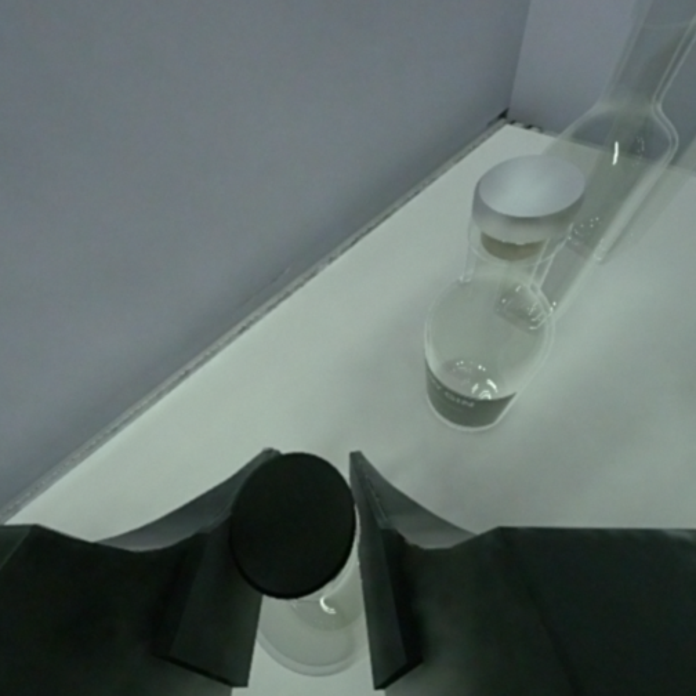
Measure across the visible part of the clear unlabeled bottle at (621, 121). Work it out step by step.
Real size ≈ 5.4 cm
Edges: (594, 105), (673, 153)
Size in the image = √((673 - 594)² + (153 - 105)²) = 92 px
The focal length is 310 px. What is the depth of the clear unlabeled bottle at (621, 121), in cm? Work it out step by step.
Distance from the camera = focal length × real size / size in the image = 310 × 5.4 / 92 = 18.2 cm
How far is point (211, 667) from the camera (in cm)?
6.1
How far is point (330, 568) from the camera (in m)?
0.064
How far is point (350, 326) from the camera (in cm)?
39.0
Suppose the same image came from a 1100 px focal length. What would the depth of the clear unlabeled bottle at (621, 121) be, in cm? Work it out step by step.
Distance from the camera = focal length × real size / size in the image = 1100 × 5.4 / 92 = 64.6 cm
